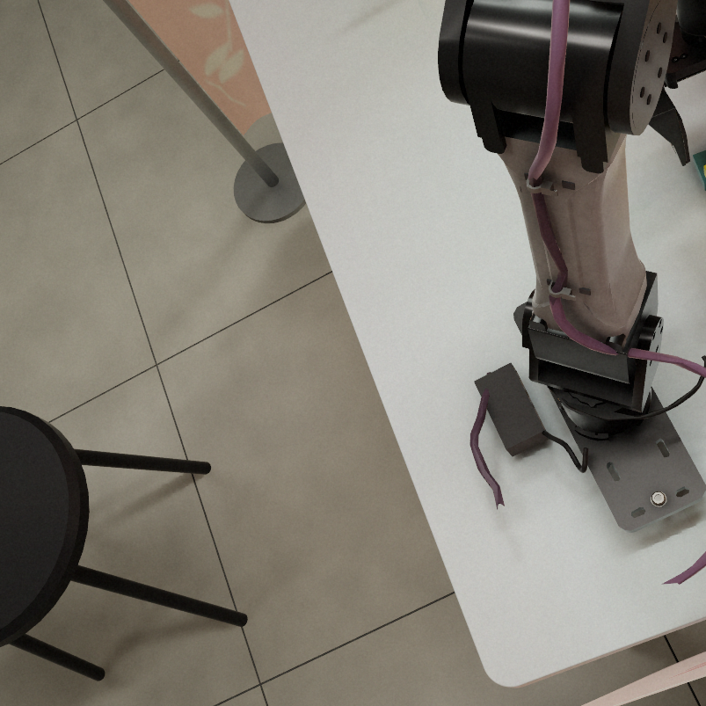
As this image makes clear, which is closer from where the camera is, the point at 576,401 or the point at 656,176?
the point at 576,401

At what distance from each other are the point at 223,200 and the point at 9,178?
511 mm

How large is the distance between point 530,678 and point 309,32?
2.161ft

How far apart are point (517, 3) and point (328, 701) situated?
1.338m

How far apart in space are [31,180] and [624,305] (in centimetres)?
174.9

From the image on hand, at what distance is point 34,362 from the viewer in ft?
6.513

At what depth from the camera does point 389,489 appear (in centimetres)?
166.5

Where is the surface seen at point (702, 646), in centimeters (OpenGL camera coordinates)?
(49.0, -41.2, -143.5)

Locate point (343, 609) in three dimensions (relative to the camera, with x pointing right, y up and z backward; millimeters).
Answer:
(-15, -404, -1628)

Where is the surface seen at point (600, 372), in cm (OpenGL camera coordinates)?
(16.3, -1.3, -67.8)

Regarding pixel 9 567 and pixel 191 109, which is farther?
pixel 191 109

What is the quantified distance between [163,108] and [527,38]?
68.13 inches

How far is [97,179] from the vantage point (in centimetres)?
207.7

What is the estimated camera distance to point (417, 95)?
3.229 ft

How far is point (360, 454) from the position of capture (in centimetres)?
170.1

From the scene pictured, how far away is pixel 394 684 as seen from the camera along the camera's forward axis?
5.133 feet

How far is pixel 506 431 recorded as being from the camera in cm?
81.6

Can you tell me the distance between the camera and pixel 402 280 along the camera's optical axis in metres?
0.927

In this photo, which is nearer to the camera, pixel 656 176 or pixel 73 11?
pixel 656 176

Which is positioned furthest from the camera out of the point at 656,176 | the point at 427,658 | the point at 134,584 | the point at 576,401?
the point at 427,658

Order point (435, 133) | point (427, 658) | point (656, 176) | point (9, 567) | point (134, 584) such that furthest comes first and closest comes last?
point (427, 658), point (134, 584), point (9, 567), point (435, 133), point (656, 176)

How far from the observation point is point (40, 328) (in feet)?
6.582

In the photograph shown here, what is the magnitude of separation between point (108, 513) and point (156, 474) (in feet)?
0.359
